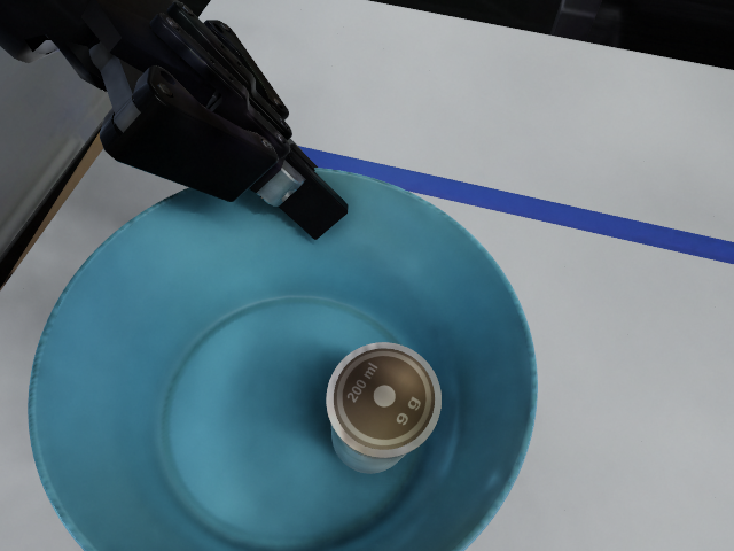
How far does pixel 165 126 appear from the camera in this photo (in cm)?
18.4

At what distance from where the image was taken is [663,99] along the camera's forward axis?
22.39 inches

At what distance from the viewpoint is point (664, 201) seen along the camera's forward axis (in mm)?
495

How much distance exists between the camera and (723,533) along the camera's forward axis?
34.9cm

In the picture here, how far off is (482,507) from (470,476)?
0.80 inches

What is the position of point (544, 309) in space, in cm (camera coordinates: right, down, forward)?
(13.1, 2.5, 43.1)

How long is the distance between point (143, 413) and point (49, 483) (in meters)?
0.070

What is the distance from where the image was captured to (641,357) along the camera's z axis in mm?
412

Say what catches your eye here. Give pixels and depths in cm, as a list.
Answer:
- small white cup (401, 400): 22.0 cm

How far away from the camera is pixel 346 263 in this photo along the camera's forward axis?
0.282 meters

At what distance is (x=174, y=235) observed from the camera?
252 millimetres

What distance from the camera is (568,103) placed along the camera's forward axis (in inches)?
22.01

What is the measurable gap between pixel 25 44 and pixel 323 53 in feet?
1.380

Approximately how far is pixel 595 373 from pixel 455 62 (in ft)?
1.126

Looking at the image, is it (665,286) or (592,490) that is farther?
(665,286)

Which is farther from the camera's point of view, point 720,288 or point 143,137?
point 720,288

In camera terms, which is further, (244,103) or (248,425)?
(248,425)

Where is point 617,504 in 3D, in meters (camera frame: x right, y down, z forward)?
(0.153, 0.140, 0.356)
